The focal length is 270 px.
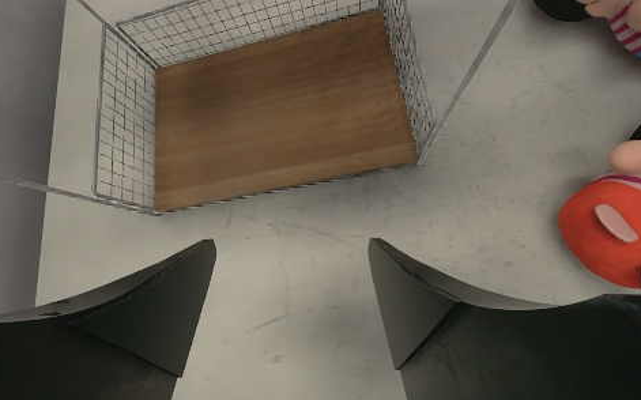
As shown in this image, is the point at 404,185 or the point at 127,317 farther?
the point at 404,185

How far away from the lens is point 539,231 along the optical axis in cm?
25.7

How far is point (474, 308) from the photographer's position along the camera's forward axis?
65 mm

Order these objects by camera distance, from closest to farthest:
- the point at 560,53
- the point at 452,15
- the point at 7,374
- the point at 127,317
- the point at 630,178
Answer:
the point at 7,374
the point at 127,317
the point at 630,178
the point at 560,53
the point at 452,15

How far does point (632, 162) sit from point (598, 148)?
0.292 ft

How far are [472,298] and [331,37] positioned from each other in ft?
1.084

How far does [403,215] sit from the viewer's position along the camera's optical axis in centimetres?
27.9

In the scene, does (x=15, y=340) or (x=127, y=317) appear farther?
(x=127, y=317)

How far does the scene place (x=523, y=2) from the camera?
0.307 metres

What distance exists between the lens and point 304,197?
300mm

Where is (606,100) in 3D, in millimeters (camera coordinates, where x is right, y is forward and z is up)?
(281, 272, 99)

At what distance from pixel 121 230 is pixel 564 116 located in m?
0.497

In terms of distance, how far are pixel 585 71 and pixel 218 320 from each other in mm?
455

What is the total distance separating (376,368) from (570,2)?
1.267 ft

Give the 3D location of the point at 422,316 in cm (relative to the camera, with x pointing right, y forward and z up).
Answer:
(3.2, 8.8, -3.7)

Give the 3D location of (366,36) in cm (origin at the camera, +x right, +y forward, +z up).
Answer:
(5.3, 31.3, 18.8)

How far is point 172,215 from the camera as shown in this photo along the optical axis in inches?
12.61

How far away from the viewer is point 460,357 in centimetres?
7.2

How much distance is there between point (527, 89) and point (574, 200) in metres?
0.135

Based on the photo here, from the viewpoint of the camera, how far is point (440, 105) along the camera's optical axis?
0.975 ft

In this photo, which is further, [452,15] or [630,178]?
[452,15]

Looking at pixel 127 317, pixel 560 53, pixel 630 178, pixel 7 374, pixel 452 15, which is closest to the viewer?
pixel 7 374

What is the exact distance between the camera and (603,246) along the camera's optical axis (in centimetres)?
19.6
